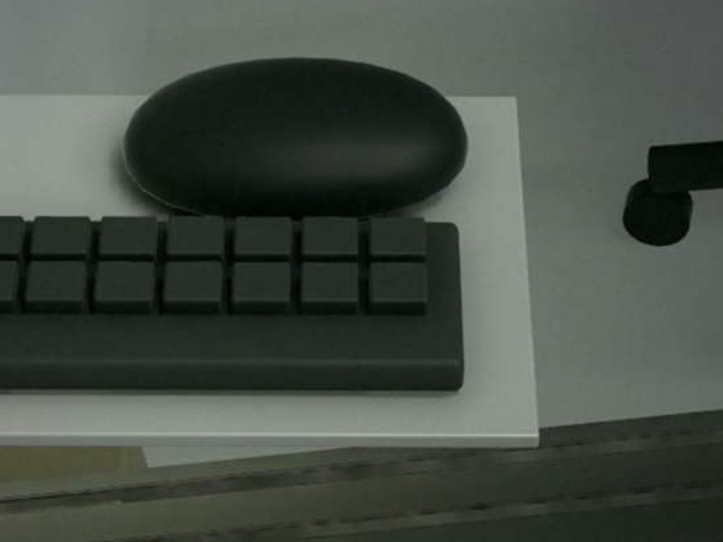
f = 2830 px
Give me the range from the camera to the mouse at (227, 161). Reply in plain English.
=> The depth of the mouse at (227, 161) is 81.5 centimeters.
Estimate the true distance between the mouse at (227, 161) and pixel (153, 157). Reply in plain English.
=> The Euclidean distance from the mouse at (227, 161) to pixel (153, 157) measures 2.4 centimeters.
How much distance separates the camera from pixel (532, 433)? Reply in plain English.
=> In camera coordinates, pixel (532, 433) has a depth of 76.6 centimeters.
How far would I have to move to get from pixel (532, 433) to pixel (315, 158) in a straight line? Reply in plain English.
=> Between pixel (532, 433) and pixel (315, 158), the distance is 10.8 centimeters.
